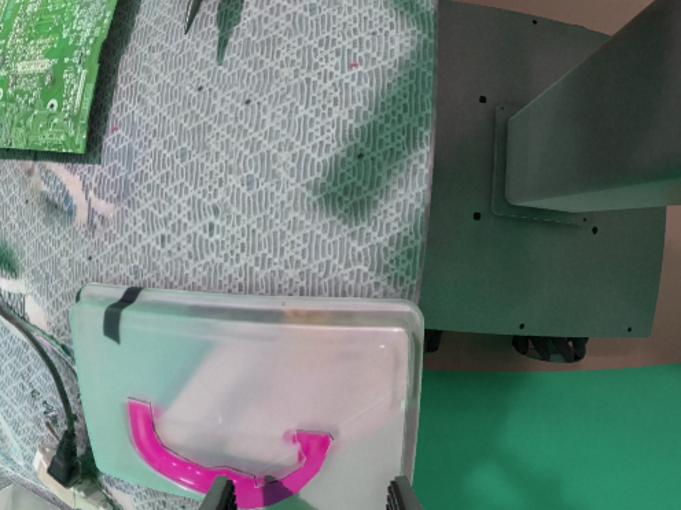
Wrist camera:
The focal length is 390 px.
Input: How far in front of the tool tip does the green circuit board seen at (35, 99) sit along the gripper's axis, ignoring sideways offset? Use cm. Just the number.
Output: 4.3
Input: Which vertical adjustment, up or down in the camera picture, aims the jaws straight at the green circuit board seen at (35, 99)?
Output: up
Input: How far laterally do the gripper fingers have to travel to be aligned with the green circuit board seen at (35, 99)? Use cm.
Output: 15.9 to the left
Input: Say whether the arm needs to shift left or right to align with point (578, 66).
Output: right
Input: How far left/right must the TCP travel to sit in line with the storage box lid? Use cm.
Output: 3.3 to the left
Input: How far to the side of the end effector does point (187, 459) lie? Use cm.
Output: 5.8 to the left
